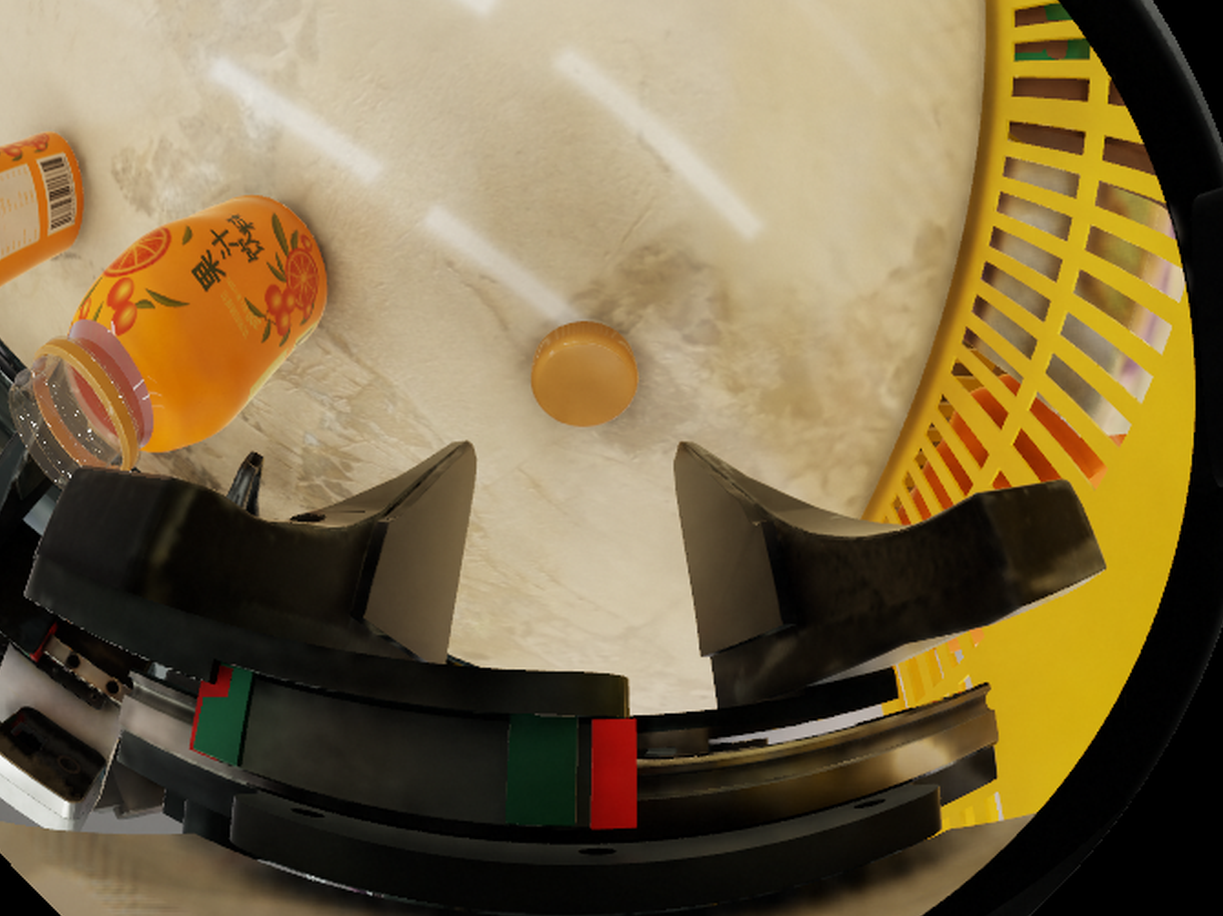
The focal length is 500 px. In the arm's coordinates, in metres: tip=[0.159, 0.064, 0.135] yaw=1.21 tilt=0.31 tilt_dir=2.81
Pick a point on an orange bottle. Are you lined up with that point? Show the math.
Orange bottle: at (209, 267)
Spot straight below the gripper: (575, 372)
Offset right in the picture ≈ -0.101 m
Offset up in the picture ≈ 0.059 m
Picture right, in the arm's axes = (cos(yaw), sin(yaw)) = (cos(1.21), sin(1.21)) = (0.353, 0.936)
Picture up, in the arm's axes = (-sin(yaw), cos(yaw)) = (-0.936, 0.353)
Move = offset right · picture right + offset up · picture up = -0.101 · (0.353, 0.936) + 0.059 · (-0.936, 0.353) = (-0.091, -0.074) m
Goal = tip + move = (0.159, 0.064) + (-0.091, -0.074) = (0.068, -0.010) m
Length of the move = √((-0.091)² + (-0.074)²) = 0.117 m
Lined up (within 0.02 m)? 0.117 ≥ 0.02, so no
